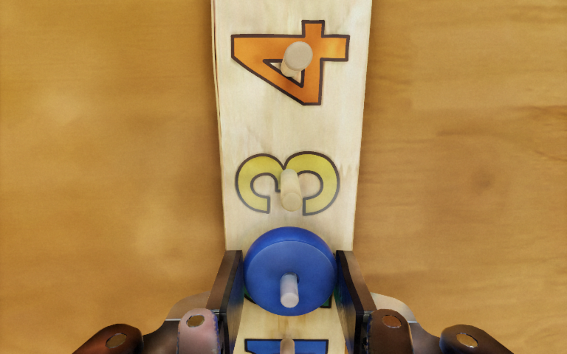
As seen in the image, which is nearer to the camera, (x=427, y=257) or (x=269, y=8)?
(x=269, y=8)

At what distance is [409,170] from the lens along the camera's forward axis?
13.8cm

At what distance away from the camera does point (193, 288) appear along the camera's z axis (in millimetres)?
155

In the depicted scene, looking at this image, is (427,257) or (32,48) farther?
(427,257)

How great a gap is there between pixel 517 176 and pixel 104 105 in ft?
0.58

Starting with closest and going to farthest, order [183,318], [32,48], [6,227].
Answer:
1. [183,318]
2. [32,48]
3. [6,227]

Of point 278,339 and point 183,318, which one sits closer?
point 183,318

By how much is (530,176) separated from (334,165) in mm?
89

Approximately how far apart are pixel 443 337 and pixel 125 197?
130mm

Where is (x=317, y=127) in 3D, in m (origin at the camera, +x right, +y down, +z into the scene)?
(0.013, -0.018, 0.120)

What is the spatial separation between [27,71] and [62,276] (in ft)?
0.31

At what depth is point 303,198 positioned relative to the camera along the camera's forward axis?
12.8cm

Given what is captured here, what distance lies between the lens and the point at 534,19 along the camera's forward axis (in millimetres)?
120

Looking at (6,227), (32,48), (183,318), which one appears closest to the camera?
(183,318)

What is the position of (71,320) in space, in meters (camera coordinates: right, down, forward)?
(-0.106, 0.072, 0.161)

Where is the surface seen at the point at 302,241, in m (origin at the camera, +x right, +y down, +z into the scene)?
(0.007, 0.025, 0.122)

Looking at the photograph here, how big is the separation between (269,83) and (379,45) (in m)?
0.05

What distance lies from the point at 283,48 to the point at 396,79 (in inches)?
1.87

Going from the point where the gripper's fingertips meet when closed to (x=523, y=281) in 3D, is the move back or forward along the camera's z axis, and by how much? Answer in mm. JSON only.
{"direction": "forward", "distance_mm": 19}

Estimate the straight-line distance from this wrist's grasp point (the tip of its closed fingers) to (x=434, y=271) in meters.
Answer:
0.07

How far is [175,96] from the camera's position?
128 millimetres

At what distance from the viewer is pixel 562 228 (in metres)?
0.15

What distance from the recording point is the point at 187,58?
0.12 meters

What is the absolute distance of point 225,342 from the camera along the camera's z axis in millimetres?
99

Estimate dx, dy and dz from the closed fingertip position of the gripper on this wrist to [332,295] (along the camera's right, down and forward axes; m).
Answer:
(0.019, 0.014, 0.007)

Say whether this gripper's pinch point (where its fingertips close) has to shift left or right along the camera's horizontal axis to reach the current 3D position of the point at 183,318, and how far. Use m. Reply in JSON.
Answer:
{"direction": "left", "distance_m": 0.031}

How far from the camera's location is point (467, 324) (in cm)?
16.2
